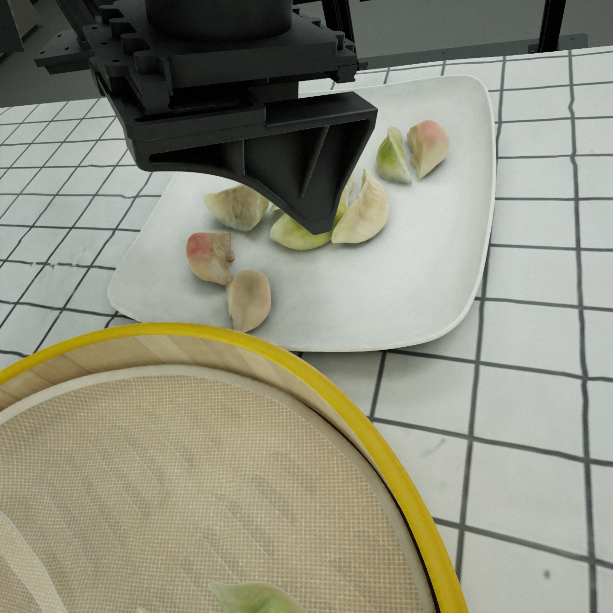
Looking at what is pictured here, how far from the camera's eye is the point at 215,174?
177mm

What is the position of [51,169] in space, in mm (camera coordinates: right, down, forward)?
(-253, -136, 448)

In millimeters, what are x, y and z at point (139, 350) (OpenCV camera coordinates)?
(-80, 21, 217)

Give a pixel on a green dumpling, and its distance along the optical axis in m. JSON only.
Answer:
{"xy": [393, 159], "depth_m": 0.298}

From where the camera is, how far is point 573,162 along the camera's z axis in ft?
0.94

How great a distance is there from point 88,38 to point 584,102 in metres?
0.32

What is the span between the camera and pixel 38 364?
209 mm

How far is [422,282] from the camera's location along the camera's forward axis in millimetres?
256

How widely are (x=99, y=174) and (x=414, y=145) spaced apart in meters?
0.29

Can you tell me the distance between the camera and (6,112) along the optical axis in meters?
0.56

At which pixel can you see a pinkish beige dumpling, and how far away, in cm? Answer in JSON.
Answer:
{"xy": [431, 146], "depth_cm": 29.2}

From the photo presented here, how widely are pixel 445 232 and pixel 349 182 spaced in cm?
7.6

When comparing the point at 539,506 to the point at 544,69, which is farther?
the point at 544,69

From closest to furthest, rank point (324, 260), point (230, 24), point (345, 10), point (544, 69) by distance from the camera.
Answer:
point (230, 24) < point (324, 260) < point (544, 69) < point (345, 10)

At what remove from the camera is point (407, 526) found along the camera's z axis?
17.1 cm

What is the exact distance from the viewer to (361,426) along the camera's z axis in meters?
0.15

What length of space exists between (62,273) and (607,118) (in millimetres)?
408

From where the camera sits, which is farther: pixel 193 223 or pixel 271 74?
pixel 193 223

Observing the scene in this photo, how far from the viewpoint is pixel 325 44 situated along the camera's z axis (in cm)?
17.0
